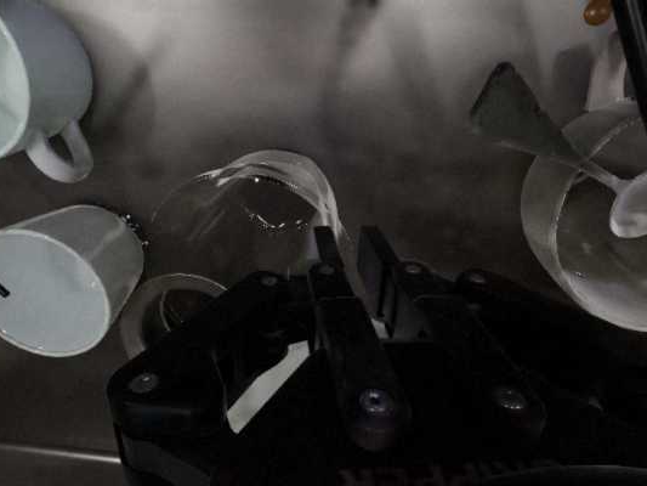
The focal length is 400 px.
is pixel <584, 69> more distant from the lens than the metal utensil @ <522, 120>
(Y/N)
Y

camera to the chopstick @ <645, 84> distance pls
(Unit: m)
0.159 m

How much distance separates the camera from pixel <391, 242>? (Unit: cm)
28.1 cm

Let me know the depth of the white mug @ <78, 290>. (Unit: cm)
23.0 cm

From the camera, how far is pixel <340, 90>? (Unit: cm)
24.4 cm

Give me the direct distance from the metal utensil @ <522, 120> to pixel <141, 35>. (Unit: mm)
219 mm

